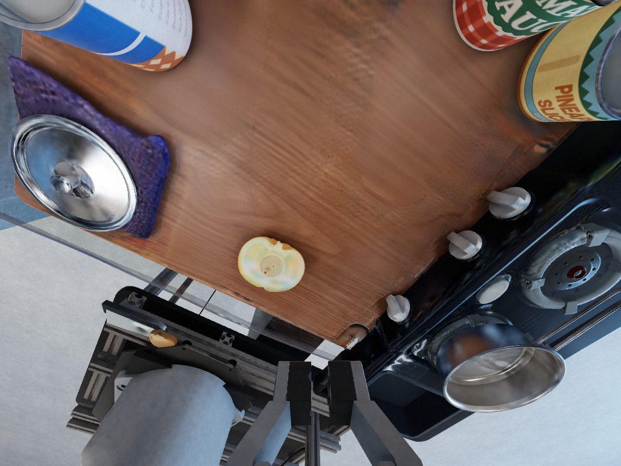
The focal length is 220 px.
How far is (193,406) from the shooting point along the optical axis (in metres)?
0.272

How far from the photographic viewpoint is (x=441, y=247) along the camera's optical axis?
0.229 meters

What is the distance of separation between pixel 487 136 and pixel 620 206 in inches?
4.17

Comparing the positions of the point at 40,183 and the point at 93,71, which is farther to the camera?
the point at 40,183

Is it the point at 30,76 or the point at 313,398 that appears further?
the point at 313,398

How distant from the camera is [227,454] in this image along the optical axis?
446 mm

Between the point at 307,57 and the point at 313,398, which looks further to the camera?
the point at 313,398

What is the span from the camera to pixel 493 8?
124 millimetres

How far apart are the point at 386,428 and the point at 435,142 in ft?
0.647

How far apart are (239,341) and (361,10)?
417 millimetres

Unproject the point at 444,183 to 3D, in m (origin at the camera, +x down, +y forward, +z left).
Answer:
(-0.045, 0.201, -0.122)

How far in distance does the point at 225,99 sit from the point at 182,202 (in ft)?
0.332

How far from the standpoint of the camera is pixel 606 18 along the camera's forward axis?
0.392 ft

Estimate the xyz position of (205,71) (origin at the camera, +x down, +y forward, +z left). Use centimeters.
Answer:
(-12.1, 16.5, 7.8)

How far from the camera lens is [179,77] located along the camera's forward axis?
0.167 metres

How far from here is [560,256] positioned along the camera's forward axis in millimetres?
184

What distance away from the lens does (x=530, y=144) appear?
186mm
